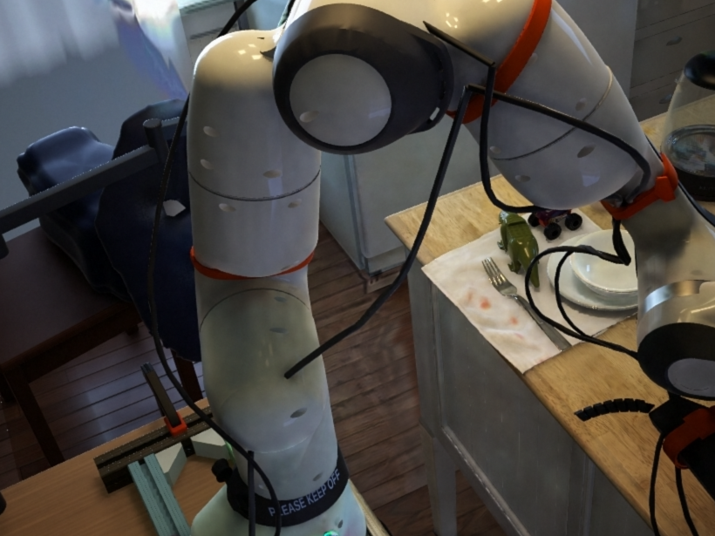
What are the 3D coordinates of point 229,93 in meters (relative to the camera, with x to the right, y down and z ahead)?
(-0.094, -0.129, 0.693)

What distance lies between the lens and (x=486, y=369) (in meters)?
1.505

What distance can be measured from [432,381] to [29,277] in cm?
108.7

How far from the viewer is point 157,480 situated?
121.0cm

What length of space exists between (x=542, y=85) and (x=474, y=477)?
1.192 m

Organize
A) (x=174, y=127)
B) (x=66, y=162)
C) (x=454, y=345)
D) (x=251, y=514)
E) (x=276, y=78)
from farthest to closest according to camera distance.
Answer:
(x=66, y=162)
(x=454, y=345)
(x=174, y=127)
(x=251, y=514)
(x=276, y=78)

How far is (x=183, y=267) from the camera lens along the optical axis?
72.22 inches

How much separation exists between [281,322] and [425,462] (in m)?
1.212

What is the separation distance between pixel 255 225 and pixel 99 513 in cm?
64.3

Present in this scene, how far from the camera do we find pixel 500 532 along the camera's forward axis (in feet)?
6.993

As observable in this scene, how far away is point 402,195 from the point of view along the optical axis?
2.687 metres

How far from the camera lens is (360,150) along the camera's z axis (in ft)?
2.113

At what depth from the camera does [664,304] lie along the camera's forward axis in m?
0.802

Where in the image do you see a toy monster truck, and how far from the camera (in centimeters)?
(549, 216), 146.7 centimeters

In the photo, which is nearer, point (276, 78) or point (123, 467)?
point (276, 78)

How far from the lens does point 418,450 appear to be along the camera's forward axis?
233.0 cm

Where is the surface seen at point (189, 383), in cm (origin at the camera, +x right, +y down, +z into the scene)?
(-43.5, 29.8, 243.8)

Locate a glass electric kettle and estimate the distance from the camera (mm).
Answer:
(712,150), 1450 mm

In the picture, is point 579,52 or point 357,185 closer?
point 579,52

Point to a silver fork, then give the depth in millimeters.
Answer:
(505, 288), 1405 millimeters
